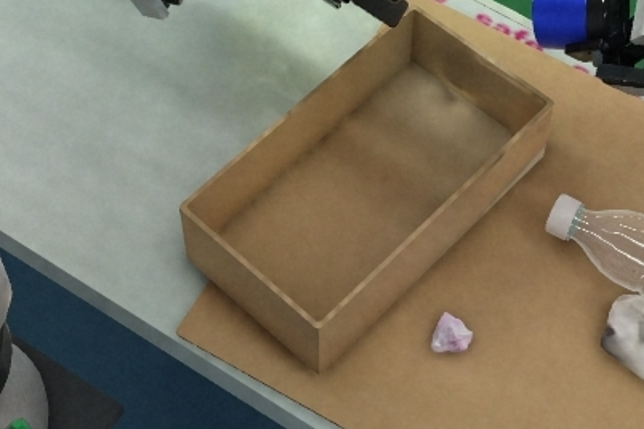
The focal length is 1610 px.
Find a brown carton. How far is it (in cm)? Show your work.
Location: (300, 188)
Endpoints: (237, 302), (488, 56)
Size in pixels = sqrt((488 - 237)**2 + (302 - 56)**2) = 351 px
Physical size ~ 27.5 cm
Depth = focal length * physical size / size in pixels = 1610 * 27.5 / 351 = 126.1 cm
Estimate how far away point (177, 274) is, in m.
1.233
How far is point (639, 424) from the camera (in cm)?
117.1
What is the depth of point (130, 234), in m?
1.253
